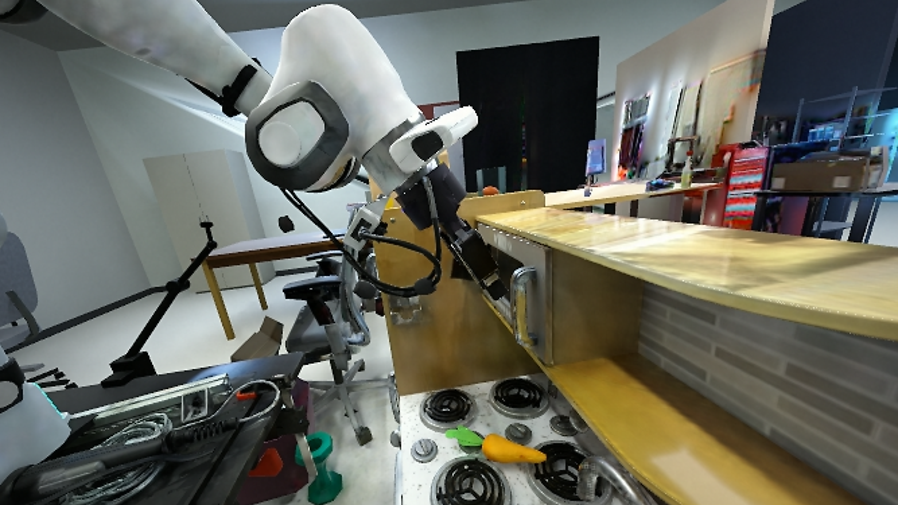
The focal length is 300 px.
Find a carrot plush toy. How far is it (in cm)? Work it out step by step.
Position in the image: (513, 453)
Edges: (448, 429), (533, 463)
Size in the image = √((533 − 448)² + (463 − 429)²) = 92 px
True size ≈ 16.0 cm
Distance from the camera = focal length × true size ÷ size in the image = 300 × 16.0 ÷ 92 = 52.2 cm
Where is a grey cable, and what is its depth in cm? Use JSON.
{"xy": [73, 497], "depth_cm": 39.2}
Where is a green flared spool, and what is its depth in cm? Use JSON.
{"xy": [323, 446], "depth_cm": 110.1}
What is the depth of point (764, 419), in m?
0.275
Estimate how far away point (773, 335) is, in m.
0.258
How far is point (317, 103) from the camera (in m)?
0.283
